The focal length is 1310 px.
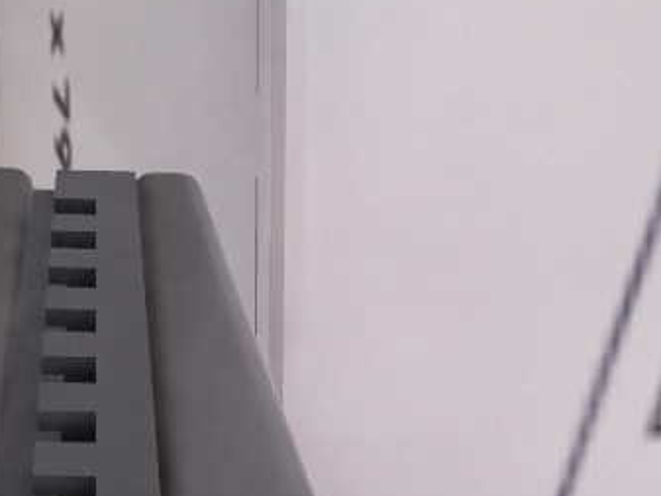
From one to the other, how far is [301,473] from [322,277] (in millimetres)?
50

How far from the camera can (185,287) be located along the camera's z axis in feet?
0.18

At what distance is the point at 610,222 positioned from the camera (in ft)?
0.34

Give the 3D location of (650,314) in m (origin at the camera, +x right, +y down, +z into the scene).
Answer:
(0.024, 0.005, 0.106)

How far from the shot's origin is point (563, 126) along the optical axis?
9.9 cm

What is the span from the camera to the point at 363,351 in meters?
0.09

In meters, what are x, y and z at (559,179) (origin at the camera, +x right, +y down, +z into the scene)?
(0.016, -0.005, 0.100)

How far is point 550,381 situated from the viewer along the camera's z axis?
103mm

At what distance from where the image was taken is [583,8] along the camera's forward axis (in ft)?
0.32

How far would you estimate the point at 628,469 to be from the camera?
4.26 inches

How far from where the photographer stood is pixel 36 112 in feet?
0.46

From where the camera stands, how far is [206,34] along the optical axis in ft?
0.32

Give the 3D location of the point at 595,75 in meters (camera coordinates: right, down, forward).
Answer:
(0.019, -0.012, 0.099)
